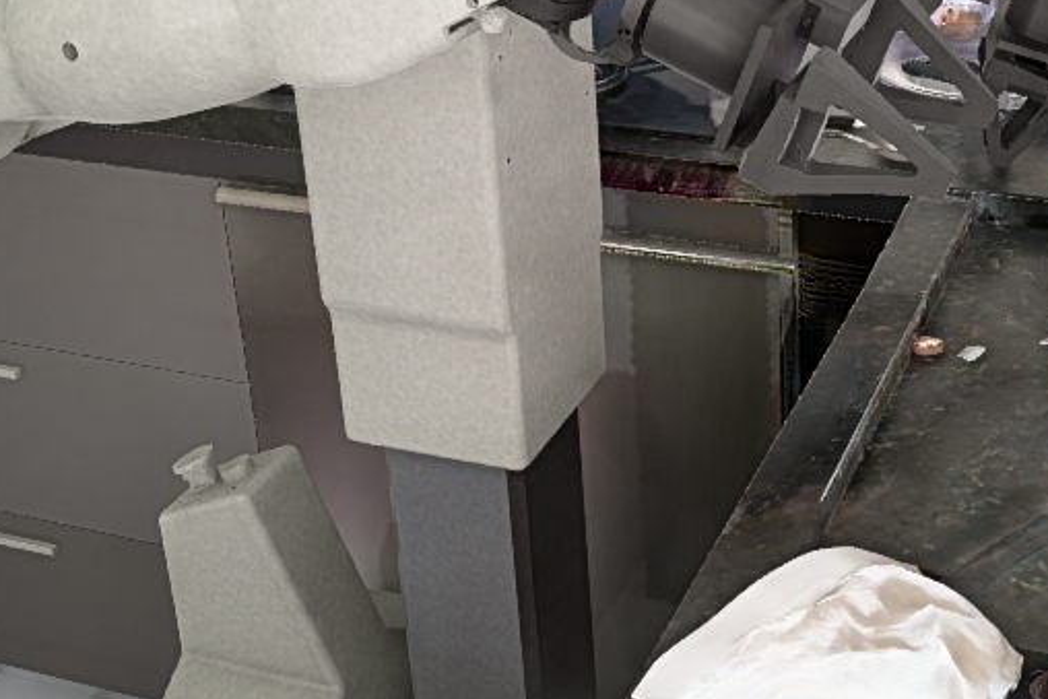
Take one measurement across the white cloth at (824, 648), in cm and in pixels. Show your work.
Physical size ~ 18.5 cm
Edge pixels: (670, 648), (1012, 648)
Size in pixels = 1012 - 670 = 342 px
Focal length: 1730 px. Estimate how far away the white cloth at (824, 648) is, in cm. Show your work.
Depth = focal length * physical size / size in pixels = 1730 * 18.5 / 342 = 93.6 cm
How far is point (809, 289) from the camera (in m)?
1.558
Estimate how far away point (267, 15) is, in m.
0.842
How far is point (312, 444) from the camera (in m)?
1.817
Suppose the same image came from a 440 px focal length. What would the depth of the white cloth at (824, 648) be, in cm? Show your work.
Depth = focal length * physical size / size in pixels = 440 * 18.5 / 342 = 23.8 cm
